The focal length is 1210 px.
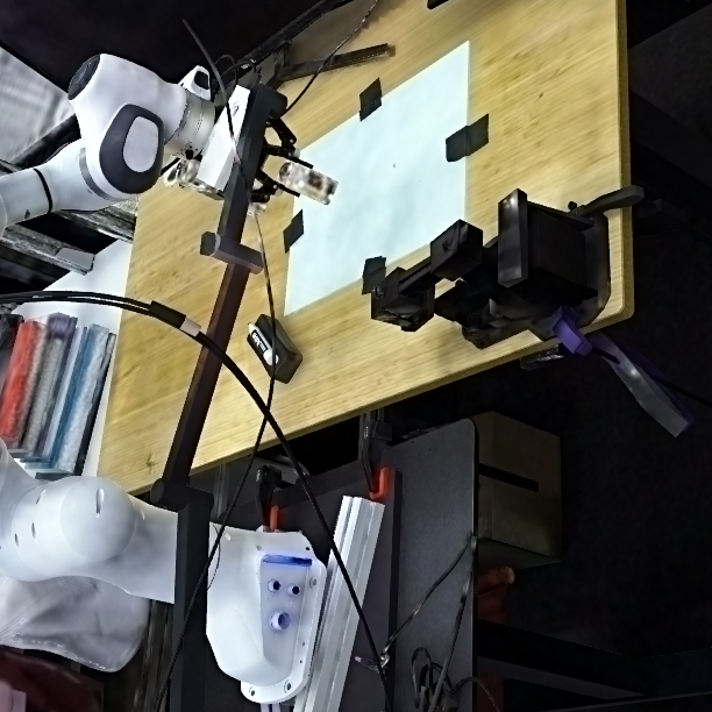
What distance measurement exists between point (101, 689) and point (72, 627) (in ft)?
0.504

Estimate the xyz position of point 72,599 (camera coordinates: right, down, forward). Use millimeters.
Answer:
(-493, 424, 2116)

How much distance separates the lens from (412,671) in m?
1.456

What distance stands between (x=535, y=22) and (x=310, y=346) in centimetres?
55.8

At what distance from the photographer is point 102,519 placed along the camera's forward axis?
4.369 ft

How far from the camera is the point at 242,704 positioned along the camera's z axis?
1736mm

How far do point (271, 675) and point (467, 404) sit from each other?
47.53 inches

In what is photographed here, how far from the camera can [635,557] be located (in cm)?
215.9

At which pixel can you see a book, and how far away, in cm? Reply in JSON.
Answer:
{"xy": [52, 357], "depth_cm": 246.5}

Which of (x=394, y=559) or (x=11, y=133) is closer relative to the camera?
(x=394, y=559)

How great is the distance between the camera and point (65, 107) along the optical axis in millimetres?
3109

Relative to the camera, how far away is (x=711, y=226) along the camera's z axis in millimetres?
2252

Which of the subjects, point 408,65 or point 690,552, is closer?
point 408,65

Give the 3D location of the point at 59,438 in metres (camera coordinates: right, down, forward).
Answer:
(-0.584, 0.162, 2.399)

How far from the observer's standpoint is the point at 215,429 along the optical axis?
6.355 feet

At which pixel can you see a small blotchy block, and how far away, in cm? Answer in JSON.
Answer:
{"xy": [308, 179], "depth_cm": 172.9}

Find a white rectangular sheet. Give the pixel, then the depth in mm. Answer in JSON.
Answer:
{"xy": [391, 204], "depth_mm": 1732}

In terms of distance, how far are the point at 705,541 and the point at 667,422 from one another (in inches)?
33.33

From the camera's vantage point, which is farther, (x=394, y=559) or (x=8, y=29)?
(x=8, y=29)

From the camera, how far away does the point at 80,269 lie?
2.685m
